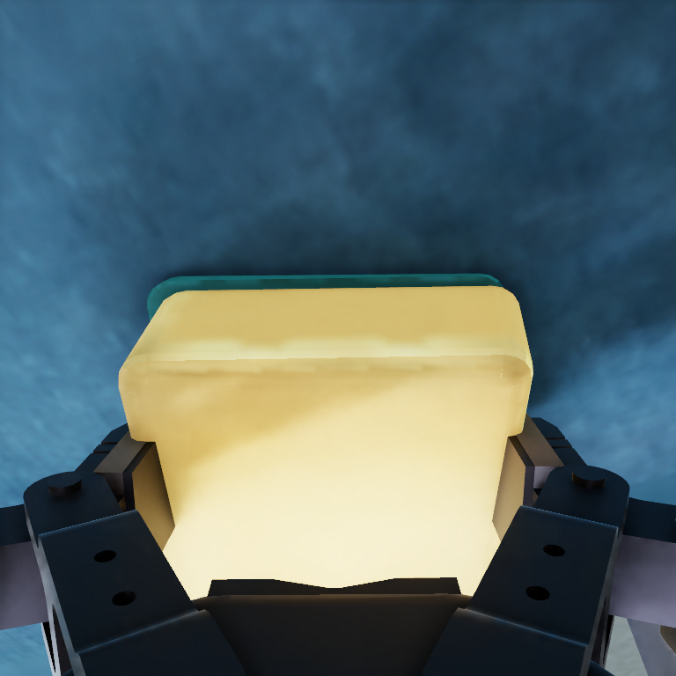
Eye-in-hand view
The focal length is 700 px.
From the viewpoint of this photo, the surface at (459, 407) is 5 inches away.
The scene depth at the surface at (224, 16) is 4 inches.
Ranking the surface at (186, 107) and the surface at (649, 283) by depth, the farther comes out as the surface at (649, 283).
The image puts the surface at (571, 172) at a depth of 5 inches.
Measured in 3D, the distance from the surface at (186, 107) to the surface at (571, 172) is 3 inches.
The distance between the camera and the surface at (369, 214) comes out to 5 inches.
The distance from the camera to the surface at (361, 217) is 5 inches.
